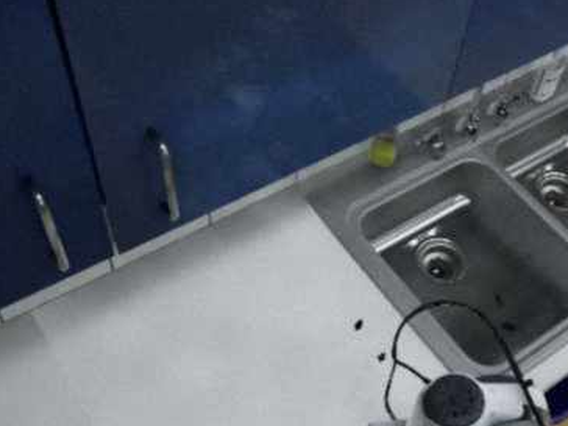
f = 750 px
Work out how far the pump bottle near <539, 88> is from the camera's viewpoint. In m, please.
1.71 meters.
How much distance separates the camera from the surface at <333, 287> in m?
1.42 meters.
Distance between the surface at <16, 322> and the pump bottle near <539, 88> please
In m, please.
1.22 meters.
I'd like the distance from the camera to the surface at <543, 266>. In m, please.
1.58 meters.
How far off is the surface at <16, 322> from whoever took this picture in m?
1.36 meters.
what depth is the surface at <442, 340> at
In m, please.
1.35 meters.
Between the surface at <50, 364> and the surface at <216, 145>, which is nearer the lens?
The surface at <216, 145>.
